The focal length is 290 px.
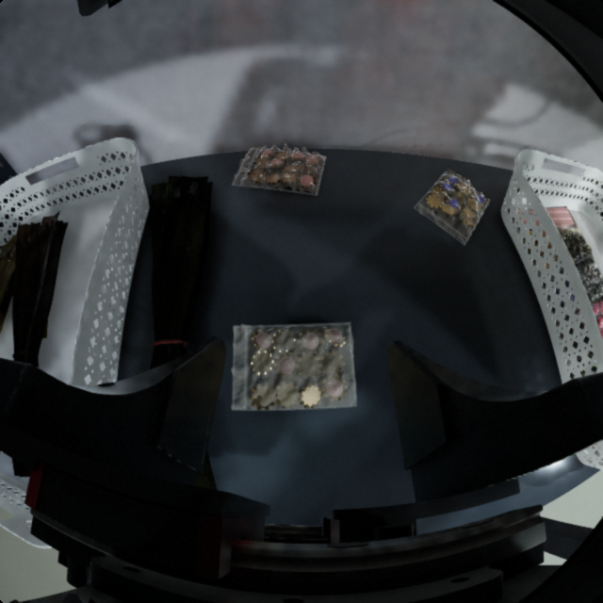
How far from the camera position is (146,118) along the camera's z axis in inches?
9.15

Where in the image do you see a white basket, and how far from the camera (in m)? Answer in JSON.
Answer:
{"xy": [70, 329], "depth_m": 0.198}

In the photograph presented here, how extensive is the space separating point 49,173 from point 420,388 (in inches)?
18.14

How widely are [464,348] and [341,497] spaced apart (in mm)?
141

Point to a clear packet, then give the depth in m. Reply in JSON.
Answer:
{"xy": [327, 372], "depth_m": 0.179}

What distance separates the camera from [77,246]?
23.2cm

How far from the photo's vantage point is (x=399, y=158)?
280 mm

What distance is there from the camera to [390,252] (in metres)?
0.231

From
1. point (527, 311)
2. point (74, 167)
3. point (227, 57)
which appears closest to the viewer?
point (227, 57)

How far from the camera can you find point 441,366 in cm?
10.0

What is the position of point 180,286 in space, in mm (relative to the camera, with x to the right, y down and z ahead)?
(-87, -10, 197)

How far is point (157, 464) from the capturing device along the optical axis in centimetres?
7.8

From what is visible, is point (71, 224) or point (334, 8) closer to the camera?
point (334, 8)

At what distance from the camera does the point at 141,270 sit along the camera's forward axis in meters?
0.223

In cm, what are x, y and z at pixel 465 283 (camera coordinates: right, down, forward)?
(14.0, -1.6, 22.1)

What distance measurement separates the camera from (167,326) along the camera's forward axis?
186mm

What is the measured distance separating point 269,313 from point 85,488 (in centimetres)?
18.5

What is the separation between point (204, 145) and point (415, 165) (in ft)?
0.759

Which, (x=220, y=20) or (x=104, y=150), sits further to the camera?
(x=104, y=150)
